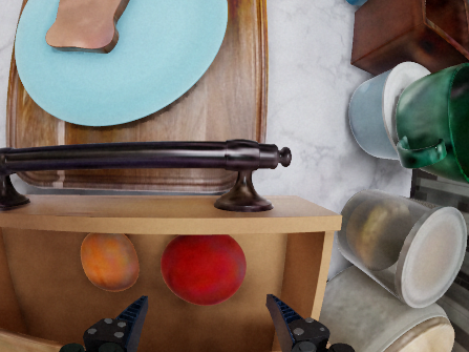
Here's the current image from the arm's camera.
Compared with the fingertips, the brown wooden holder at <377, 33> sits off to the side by 19.0 centimetres to the right.
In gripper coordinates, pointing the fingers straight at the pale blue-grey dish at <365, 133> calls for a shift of 18.2 centimetres to the right and 13.3 centimetres up.
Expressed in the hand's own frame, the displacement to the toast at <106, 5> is 11.0 centimetres to the left, 27.5 centimetres up and 8.2 centimetres forward.
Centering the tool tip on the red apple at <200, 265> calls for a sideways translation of 0.5 centimetres to the left.
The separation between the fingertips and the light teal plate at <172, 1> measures 30.1 centimetres.
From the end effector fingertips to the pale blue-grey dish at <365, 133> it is 24.0 centimetres.
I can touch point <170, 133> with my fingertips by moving 3.7 centimetres to the left, 12.5 centimetres up and 10.1 centimetres forward.
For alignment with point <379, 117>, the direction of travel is right.
